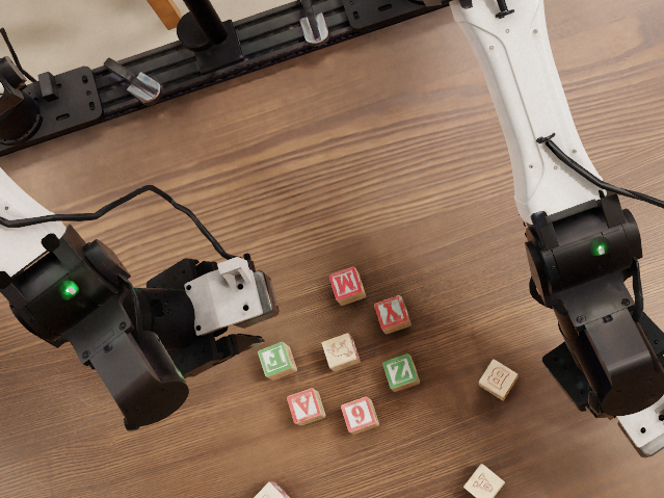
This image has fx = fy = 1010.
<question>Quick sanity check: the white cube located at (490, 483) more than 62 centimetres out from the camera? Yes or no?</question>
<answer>Yes.</answer>
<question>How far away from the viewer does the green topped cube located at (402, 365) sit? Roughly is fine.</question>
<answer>105 centimetres.</answer>
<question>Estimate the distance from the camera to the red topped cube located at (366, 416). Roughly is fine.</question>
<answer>105 centimetres.</answer>
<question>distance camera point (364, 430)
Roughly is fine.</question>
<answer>107 centimetres.</answer>
